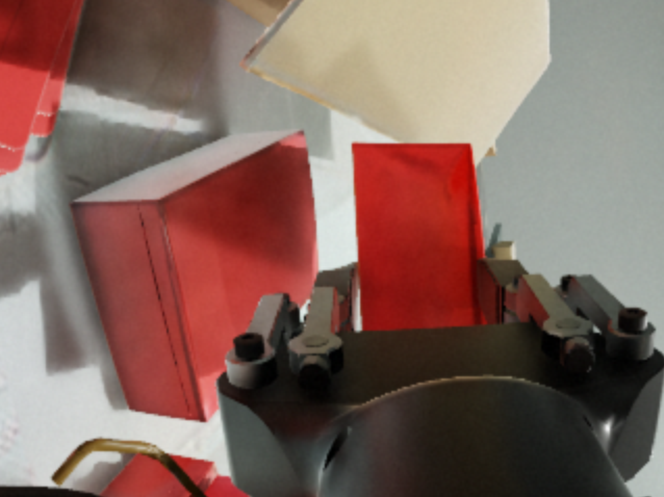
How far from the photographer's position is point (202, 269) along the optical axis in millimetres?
249

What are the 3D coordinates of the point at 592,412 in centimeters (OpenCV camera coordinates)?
(4.5, 3.0, 9.9)

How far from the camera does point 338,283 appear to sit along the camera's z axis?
0.19 meters

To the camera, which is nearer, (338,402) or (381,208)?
(338,402)

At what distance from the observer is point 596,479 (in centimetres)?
6.7

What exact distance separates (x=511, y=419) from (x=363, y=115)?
0.20 metres

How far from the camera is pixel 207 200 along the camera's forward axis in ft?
0.83

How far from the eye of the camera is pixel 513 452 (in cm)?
7.0

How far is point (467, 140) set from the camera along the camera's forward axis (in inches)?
17.41

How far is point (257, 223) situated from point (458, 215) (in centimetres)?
11.6

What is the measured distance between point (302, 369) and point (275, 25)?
0.10 metres

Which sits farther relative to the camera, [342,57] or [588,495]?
[342,57]

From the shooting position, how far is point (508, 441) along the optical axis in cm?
7.2

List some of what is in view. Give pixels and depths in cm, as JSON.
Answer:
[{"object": "red paper carton", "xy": [53, 92], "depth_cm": 21.7}]

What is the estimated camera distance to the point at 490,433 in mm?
74

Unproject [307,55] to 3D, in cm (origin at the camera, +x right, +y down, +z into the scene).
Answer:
(-0.8, -6.0, 18.6)

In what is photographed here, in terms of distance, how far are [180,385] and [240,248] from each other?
0.223 feet
